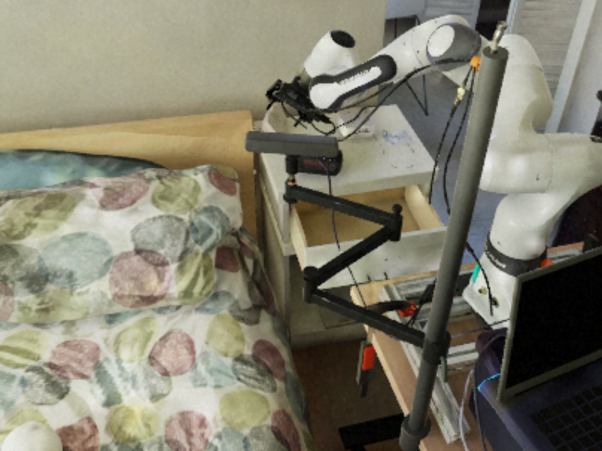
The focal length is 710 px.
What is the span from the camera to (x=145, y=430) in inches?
62.83

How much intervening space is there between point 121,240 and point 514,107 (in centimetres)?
101.0

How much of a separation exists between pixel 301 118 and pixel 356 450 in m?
0.936

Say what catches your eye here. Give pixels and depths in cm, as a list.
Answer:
- dotted pillow (3, 267): 178.2 cm

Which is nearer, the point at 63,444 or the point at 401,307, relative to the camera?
the point at 401,307

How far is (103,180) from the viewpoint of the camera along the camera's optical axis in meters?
1.860

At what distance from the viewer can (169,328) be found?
5.964 ft

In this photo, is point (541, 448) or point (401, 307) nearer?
point (541, 448)

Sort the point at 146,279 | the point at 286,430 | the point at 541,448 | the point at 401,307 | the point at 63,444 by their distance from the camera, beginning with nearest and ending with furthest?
the point at 541,448
the point at 401,307
the point at 63,444
the point at 286,430
the point at 146,279

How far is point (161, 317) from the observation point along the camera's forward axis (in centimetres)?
183.2

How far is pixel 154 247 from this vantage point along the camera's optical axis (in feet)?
5.937

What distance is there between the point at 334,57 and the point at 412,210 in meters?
0.553

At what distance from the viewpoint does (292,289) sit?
2.454 metres

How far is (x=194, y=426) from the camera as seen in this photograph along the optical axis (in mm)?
1623

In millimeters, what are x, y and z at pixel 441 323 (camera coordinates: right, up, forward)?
(222, -155, 1132)

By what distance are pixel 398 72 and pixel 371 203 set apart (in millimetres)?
583

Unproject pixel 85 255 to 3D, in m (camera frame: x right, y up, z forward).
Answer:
(-0.539, -0.074, 1.789)

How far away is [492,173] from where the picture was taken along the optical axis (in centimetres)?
126.9
